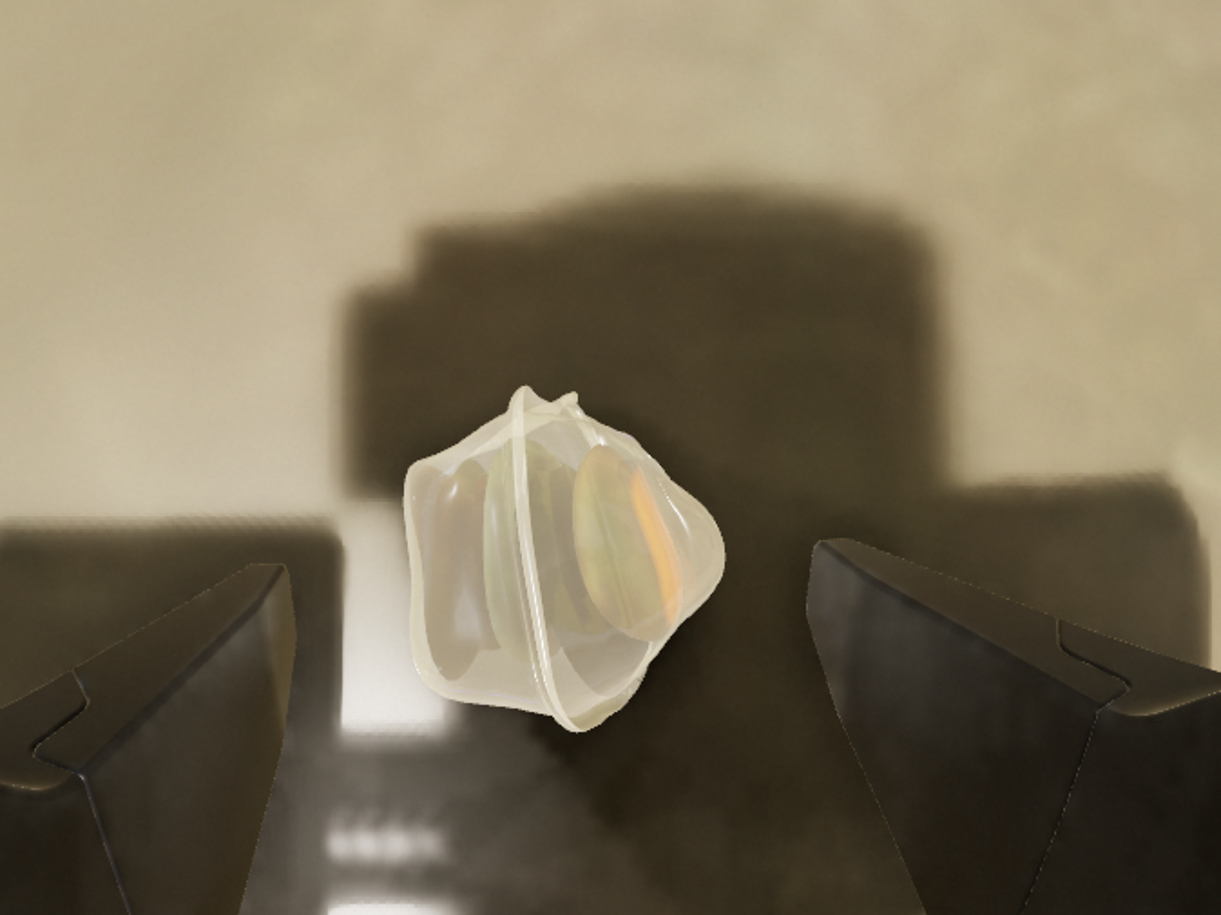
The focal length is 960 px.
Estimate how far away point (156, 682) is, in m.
0.07
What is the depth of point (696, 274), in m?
0.14
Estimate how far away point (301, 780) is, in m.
0.12
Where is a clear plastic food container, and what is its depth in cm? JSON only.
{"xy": [611, 562], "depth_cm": 10.2}
